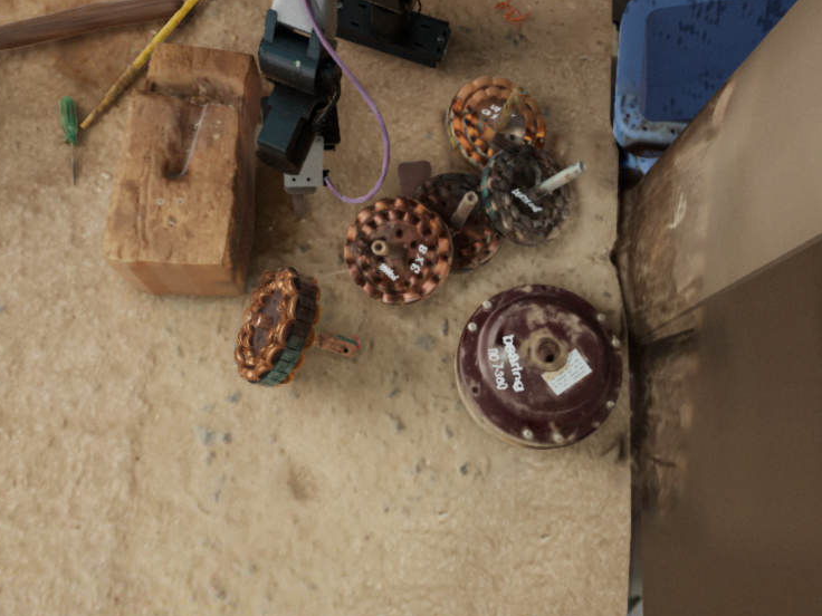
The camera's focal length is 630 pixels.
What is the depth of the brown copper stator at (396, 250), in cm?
93.6
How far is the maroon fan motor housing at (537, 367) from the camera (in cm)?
93.9
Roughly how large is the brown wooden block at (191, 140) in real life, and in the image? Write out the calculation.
Physical size ~ 37.2 cm
Opposite edges: (171, 294), (204, 46)
Apparent size = sqrt((204 - 171)**2 + (294 - 46)**2) = 250 px
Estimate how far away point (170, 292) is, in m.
0.92
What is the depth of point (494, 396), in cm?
87.4
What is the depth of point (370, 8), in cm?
106.0
